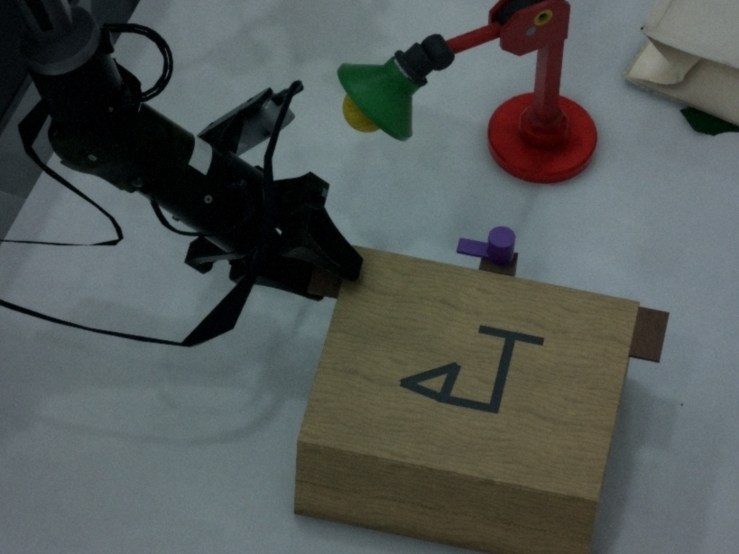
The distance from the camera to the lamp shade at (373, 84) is 2.6 m.
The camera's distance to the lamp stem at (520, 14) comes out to 2.6 m.
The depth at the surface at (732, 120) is 2.8 m.
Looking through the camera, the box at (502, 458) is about 2.4 m away.
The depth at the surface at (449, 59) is 2.6 m.
